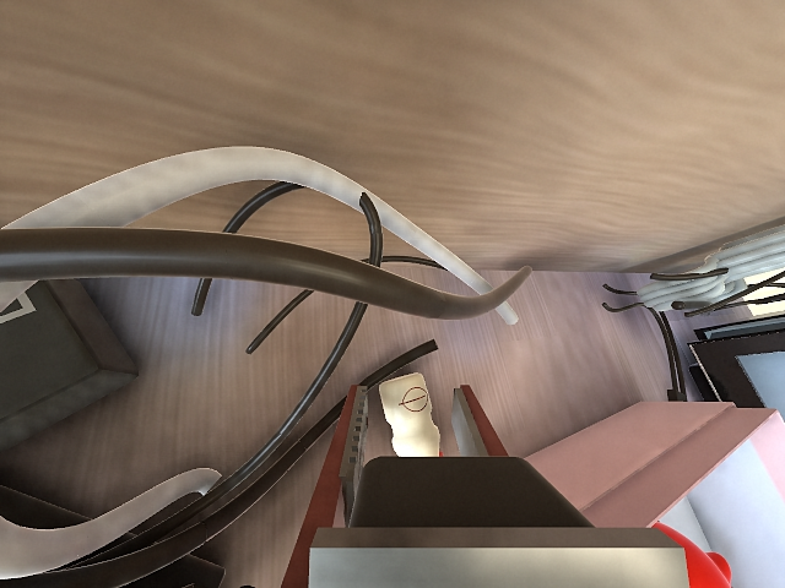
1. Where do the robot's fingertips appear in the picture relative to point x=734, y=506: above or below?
Above.
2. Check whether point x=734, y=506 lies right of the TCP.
Yes.
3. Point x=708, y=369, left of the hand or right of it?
right
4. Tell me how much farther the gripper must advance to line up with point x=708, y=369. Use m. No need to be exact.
0.11
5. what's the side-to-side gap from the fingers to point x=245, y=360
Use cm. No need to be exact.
left by 8
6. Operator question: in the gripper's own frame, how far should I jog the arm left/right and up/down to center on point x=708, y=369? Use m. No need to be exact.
right by 0.27, down by 0.05
